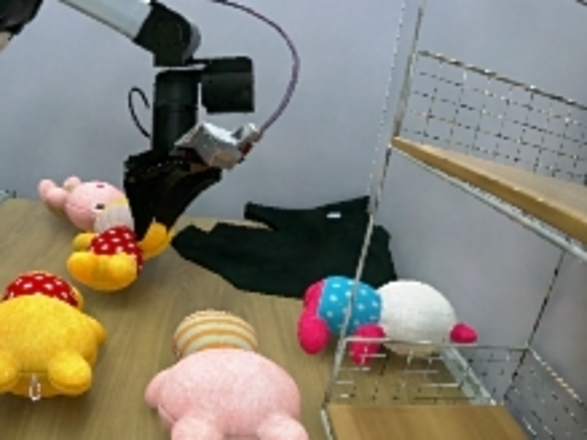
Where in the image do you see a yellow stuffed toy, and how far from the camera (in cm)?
(100,253), 54.4 cm

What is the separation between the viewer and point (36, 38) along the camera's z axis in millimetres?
845

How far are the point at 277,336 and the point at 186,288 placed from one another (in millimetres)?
153

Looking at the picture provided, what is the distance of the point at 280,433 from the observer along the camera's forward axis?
30.7 centimetres

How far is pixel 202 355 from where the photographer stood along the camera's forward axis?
351 mm

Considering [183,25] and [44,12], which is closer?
[183,25]

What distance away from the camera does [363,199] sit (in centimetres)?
100.5

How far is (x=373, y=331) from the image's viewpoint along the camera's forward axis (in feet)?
1.680

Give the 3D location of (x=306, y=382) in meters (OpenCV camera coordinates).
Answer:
(0.013, 0.161, 0.471)

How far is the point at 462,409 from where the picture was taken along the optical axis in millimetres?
425

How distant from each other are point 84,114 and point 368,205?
60.7 centimetres

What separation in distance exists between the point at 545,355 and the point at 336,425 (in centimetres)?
21.5

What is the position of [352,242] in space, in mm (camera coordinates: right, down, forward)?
(103, 39, 852)

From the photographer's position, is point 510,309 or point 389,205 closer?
point 510,309

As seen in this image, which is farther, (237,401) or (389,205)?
(389,205)

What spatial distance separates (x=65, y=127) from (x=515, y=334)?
2.852 feet

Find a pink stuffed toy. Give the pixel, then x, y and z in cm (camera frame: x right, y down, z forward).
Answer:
(264,409), at (-2.1, 13.0, 32.2)

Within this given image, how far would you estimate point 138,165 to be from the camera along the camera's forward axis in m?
0.582

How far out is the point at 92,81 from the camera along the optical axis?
0.887m
